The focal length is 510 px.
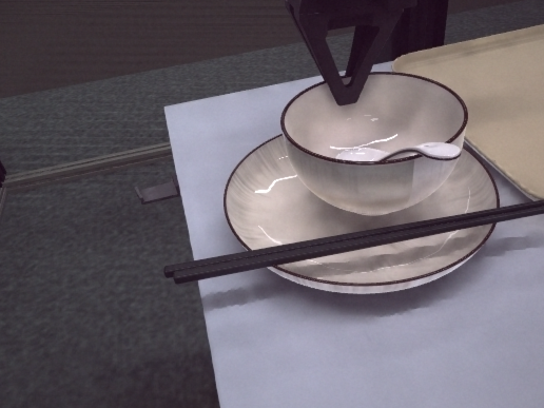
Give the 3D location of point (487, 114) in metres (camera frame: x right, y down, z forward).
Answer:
(0.192, -0.080, 0.445)

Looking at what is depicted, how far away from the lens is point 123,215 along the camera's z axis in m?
1.39

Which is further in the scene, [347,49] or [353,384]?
[347,49]

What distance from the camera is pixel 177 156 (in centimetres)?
45.0

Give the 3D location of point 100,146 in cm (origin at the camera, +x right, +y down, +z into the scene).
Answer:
(-55.4, -18.8, 167.9)

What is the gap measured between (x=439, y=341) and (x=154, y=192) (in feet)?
1.01

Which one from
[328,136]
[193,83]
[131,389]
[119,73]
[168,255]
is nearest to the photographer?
[328,136]

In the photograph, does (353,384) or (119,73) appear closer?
(353,384)

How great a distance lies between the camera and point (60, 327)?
111.4cm

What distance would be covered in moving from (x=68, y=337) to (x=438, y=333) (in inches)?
38.72

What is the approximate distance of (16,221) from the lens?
55.81 inches

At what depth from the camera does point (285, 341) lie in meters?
0.29

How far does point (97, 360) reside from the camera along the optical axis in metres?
1.04

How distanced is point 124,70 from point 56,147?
1.861 ft

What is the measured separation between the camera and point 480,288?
302mm

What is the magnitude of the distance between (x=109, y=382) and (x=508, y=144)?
2.847 feet

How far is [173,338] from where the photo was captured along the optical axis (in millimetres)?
1055
